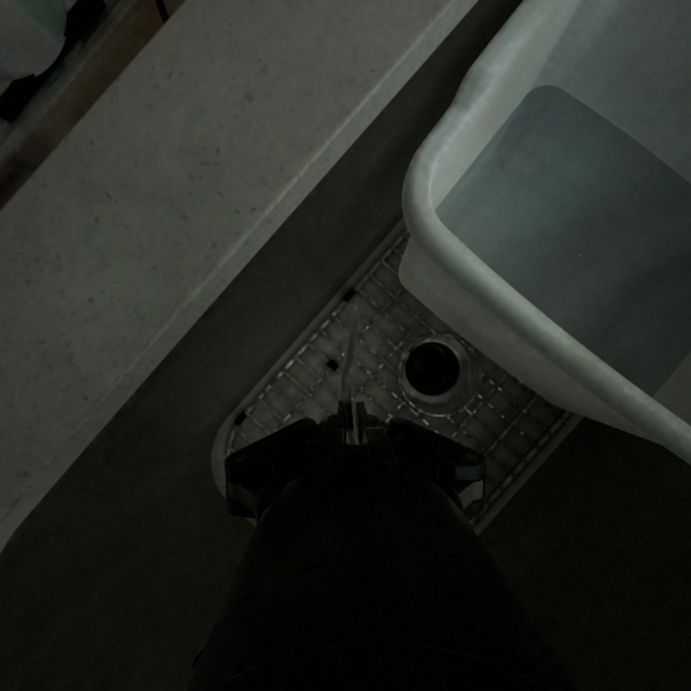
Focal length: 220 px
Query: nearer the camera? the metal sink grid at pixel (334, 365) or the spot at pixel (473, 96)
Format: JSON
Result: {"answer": "spot at pixel (473, 96)"}
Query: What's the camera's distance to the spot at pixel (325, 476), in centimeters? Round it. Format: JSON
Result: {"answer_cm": 6}
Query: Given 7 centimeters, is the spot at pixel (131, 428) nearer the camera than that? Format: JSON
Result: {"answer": false}
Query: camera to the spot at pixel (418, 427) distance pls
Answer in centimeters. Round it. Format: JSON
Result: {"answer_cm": 14}
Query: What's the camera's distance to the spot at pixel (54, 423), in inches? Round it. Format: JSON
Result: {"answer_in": 4}
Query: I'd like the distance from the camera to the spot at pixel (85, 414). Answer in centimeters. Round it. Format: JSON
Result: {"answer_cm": 11}
